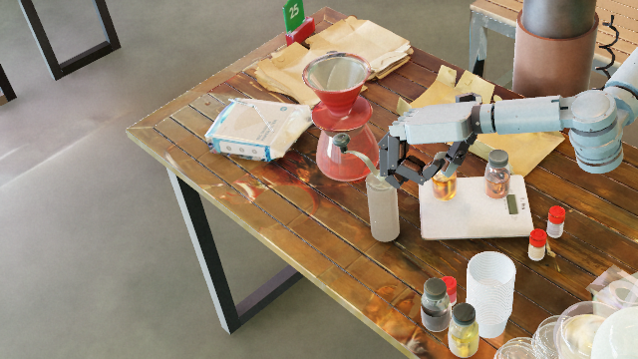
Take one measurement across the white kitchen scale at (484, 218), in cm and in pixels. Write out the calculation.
True size ≈ 18.6 cm
Edge pixels: (419, 210), (529, 205)
Apparent size = √((529 - 419)² + (210 - 205)²) = 110 px
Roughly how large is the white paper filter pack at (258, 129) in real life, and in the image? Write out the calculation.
True size ≈ 18.3 cm
Edge pixels: (212, 125), (302, 134)
Apparent size = √((302 - 212)² + (134 - 125)²) = 90 px
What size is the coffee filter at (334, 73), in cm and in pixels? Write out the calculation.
True size ≈ 10.1 cm
Edge pixels: (308, 73), (365, 73)
Apparent size = 365 - 308 = 57 px
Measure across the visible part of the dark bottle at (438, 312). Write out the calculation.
True size ≈ 4.6 cm
Edge pixels: (420, 312), (451, 312)
Apparent size = 451 - 420 = 31 px
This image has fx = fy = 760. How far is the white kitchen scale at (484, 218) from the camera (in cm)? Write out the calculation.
Depth = focal length × true size / apparent size = 760 × 18.6 / 110 = 128.5 cm
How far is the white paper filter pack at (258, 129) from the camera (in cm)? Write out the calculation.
Depth = focal length × true size / apparent size = 760 × 18.3 / 90 = 154.5 cm
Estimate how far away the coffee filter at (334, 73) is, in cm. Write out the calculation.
Depth = focal length × true size / apparent size = 760 × 10.1 / 57 = 134.7 cm
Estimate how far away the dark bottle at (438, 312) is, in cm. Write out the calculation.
Depth = focal length × true size / apparent size = 760 × 4.6 / 31 = 112.8 cm
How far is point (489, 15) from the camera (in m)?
2.31
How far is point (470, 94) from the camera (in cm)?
115.0
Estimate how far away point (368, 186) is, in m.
1.22
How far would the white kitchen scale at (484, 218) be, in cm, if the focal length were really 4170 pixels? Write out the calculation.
Depth = focal length × true size / apparent size = 4170 × 18.6 / 110 = 705.1 cm
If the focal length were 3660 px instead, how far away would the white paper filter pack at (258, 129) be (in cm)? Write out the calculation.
Depth = focal length × true size / apparent size = 3660 × 18.3 / 90 = 744.2 cm
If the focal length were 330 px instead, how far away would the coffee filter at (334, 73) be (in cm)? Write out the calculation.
Depth = focal length × true size / apparent size = 330 × 10.1 / 57 = 58.5 cm
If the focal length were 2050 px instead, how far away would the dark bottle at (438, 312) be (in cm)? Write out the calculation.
Depth = focal length × true size / apparent size = 2050 × 4.6 / 31 = 304.2 cm
